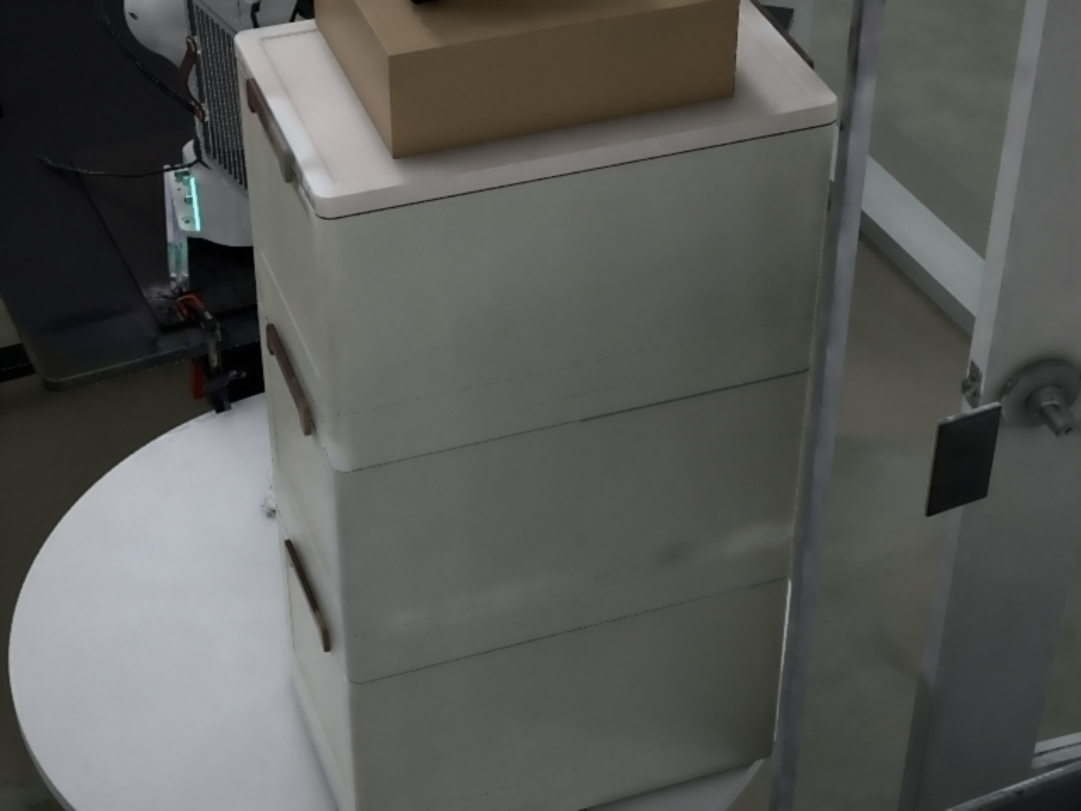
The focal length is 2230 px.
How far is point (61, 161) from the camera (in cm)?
319.8
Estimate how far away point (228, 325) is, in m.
2.889
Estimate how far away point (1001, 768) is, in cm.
294.1
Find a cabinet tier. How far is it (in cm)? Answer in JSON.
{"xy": [377, 583], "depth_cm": 206.6}
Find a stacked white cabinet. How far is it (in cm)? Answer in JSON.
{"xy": [696, 694], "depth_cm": 231.8}
